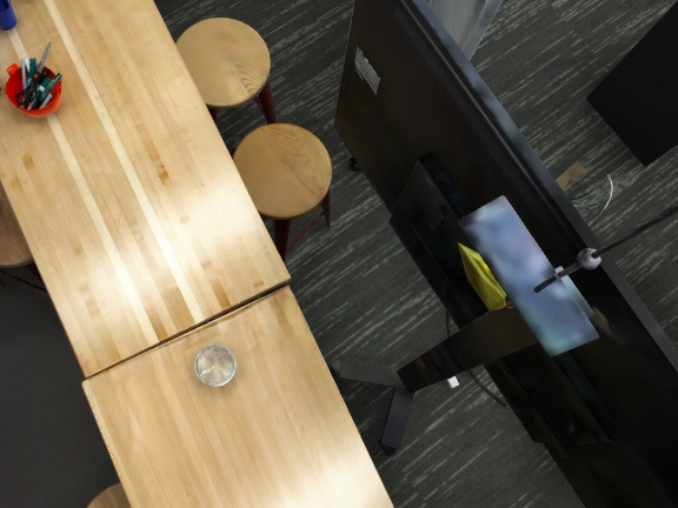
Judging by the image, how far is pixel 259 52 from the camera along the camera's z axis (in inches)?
98.74

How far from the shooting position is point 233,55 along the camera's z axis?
8.187 feet

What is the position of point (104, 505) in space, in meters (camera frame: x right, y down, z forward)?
(-0.676, 0.722, 2.136)

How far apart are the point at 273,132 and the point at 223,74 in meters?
0.259

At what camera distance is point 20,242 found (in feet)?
7.476

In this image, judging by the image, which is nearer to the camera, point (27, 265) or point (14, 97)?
point (14, 97)

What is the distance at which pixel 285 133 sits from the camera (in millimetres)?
2459

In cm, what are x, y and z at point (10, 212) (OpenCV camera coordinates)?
(-102.1, -13.0, 229.8)

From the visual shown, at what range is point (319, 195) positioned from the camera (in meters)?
2.418

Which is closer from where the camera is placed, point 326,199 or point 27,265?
point 27,265

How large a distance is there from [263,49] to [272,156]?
1.246 ft

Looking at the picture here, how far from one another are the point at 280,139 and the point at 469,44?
2.264ft

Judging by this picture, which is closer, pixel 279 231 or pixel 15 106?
pixel 15 106

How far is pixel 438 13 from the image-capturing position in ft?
9.310

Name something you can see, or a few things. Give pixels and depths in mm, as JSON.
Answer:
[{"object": "small round container", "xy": [214, 354], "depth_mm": 1908}, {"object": "stool", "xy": [280, 158], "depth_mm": 2437}, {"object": "scissors", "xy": [27, 92], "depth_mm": 1993}]

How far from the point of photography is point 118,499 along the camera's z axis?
2.144 meters

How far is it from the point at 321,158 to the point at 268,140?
0.183m

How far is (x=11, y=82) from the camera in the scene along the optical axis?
1.999m
